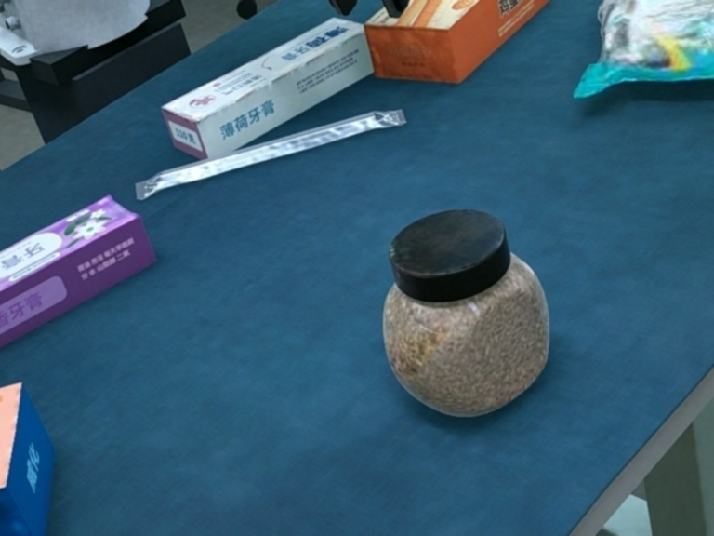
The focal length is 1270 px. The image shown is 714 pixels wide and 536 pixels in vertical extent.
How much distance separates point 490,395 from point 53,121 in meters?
0.850

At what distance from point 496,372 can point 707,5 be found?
1.418ft

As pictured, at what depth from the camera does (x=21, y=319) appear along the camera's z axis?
0.906 meters

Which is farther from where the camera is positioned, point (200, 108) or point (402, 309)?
point (200, 108)

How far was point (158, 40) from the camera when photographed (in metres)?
1.366

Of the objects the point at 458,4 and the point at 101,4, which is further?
the point at 101,4

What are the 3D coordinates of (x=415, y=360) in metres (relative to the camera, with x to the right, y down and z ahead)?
(0.031, 0.050, 0.691)

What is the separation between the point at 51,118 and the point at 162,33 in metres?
0.161

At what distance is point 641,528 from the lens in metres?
1.586

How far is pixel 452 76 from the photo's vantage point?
3.557 feet

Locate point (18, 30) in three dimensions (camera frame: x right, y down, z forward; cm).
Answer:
(-36.3, -25.5, 136.6)

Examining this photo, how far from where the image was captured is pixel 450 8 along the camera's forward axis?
109.1 centimetres

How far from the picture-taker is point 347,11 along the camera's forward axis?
3.484 ft

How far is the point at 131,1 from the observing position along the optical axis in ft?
4.407

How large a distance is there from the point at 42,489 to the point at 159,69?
0.722 m

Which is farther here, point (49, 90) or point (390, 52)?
point (49, 90)

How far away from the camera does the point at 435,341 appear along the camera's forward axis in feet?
2.231
